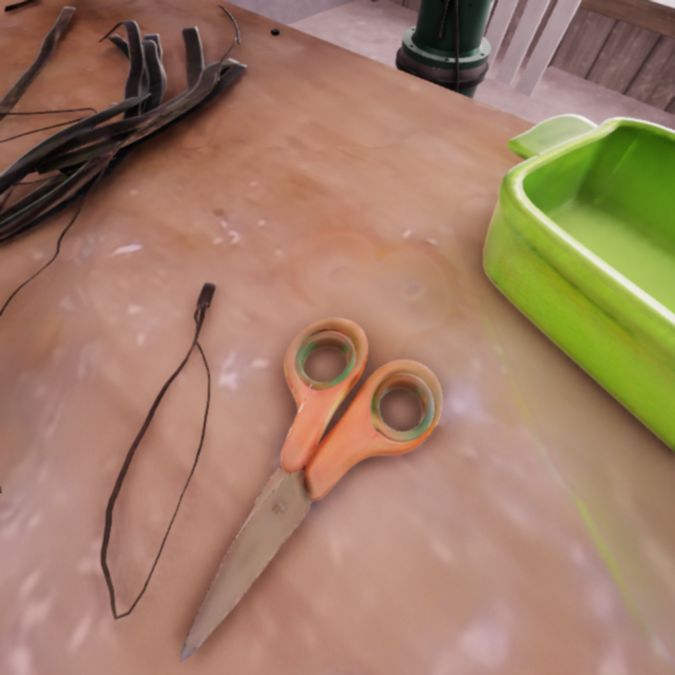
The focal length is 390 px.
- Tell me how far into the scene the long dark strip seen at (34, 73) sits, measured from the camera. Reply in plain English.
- The long dark strip seen at (34, 73) appears at a camera distance of 27.1 cm.
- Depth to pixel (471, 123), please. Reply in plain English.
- Relative to the camera, pixel (471, 123) sits at a depth of 26.4 cm.
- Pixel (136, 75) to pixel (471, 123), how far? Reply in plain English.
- The distance from pixel (136, 75) to pixel (471, 123) is 21.9 cm.
